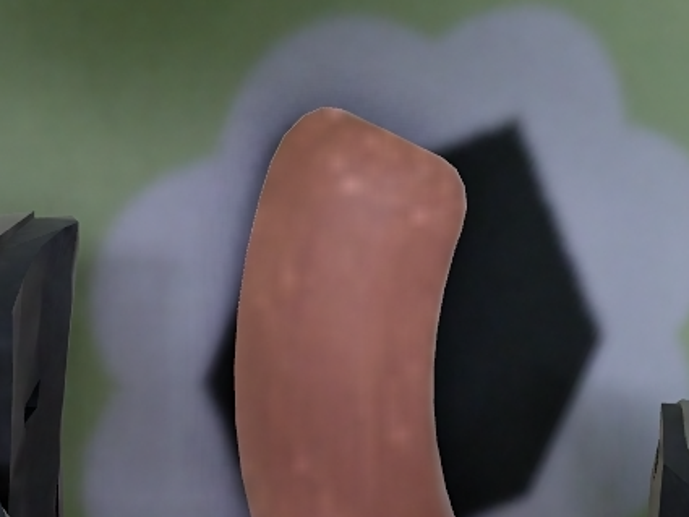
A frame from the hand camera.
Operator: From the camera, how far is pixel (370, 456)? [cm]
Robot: 15.4 centimetres
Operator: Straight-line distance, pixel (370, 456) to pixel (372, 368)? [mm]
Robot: 8 millimetres
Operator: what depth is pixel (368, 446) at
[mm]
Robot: 153 millimetres
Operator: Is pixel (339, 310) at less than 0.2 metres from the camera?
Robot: yes
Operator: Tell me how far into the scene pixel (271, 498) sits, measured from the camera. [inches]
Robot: 6.2 inches
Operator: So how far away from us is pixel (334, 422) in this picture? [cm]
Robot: 15.3 centimetres
